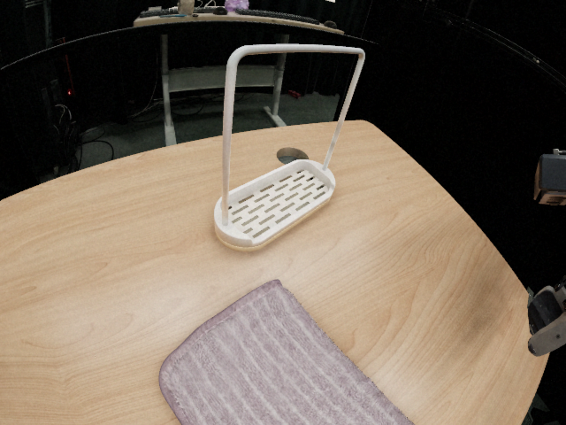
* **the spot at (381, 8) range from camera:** 978 mm
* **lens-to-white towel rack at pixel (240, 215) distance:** 263 mm
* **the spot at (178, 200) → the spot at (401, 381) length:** 307 mm
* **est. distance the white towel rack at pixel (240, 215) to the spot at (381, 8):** 1444 mm
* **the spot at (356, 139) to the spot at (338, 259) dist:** 274 mm
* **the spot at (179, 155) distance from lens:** 332 mm
